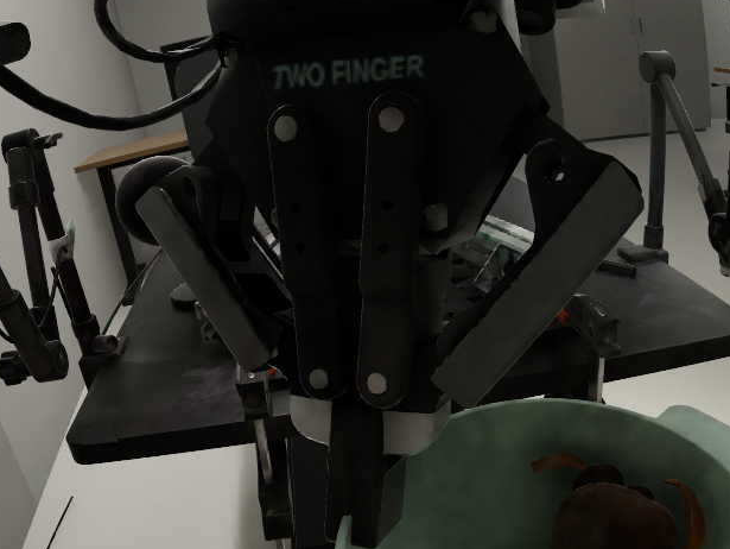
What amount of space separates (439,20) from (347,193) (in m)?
0.04

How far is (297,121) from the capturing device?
0.449 feet

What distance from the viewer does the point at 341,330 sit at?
0.466ft

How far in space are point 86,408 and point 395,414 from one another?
42.2 cm

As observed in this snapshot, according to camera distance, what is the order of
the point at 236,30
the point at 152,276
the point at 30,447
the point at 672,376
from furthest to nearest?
the point at 672,376
the point at 30,447
the point at 152,276
the point at 236,30

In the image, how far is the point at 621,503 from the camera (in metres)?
0.15

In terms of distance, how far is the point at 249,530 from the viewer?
1376 millimetres

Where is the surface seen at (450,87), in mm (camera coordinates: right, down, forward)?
(19, -40, 130)

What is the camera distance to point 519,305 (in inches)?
4.90

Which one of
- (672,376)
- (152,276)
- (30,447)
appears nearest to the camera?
(152,276)

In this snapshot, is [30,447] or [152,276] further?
[30,447]

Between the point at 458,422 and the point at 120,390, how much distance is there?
1.331ft

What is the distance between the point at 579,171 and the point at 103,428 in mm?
431

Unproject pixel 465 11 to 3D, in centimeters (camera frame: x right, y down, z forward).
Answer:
(2.4, -5.6, 12.7)

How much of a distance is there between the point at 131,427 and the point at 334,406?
35.5 centimetres

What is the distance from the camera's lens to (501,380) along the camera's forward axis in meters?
0.46

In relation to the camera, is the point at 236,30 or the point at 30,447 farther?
the point at 30,447

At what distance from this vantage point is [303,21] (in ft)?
0.44

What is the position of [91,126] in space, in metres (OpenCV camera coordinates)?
(-0.081, -0.047, 0.176)

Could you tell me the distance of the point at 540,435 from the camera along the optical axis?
0.628ft

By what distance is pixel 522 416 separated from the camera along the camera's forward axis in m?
0.19

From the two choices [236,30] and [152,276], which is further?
[152,276]

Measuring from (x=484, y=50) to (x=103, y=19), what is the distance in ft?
0.48
